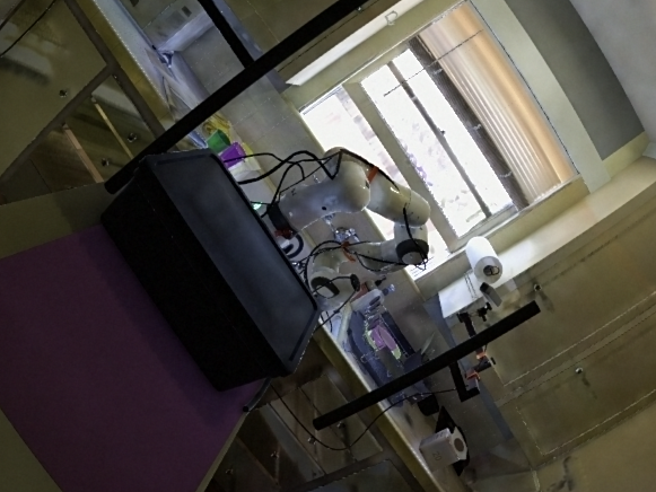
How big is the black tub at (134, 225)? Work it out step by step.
Real size ≈ 45.7 cm
Edge pixels: (118, 194), (247, 383)
Apparent size = √((247 - 118)² + (383 - 194)²) = 229 px
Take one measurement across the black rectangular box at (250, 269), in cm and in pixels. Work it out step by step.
Real size ≈ 50.6 cm
Edge pixels: (171, 152), (304, 349)
Apparent size = √((304 - 171)² + (349 - 152)²) = 238 px
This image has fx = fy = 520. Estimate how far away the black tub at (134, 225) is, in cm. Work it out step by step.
Distance = focal length × real size / apparent size = 520 × 45.7 / 229 = 103.8 cm
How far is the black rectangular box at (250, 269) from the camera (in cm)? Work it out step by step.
Distance = focal length × real size / apparent size = 520 × 50.6 / 238 = 110.6 cm
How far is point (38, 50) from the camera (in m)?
1.777
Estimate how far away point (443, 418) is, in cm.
217.6
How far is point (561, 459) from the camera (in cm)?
189.8
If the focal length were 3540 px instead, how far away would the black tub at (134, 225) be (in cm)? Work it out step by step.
Distance = focal length × real size / apparent size = 3540 × 45.7 / 229 = 706.5 cm
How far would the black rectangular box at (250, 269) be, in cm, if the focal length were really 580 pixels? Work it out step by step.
Distance = focal length × real size / apparent size = 580 × 50.6 / 238 = 123.3 cm
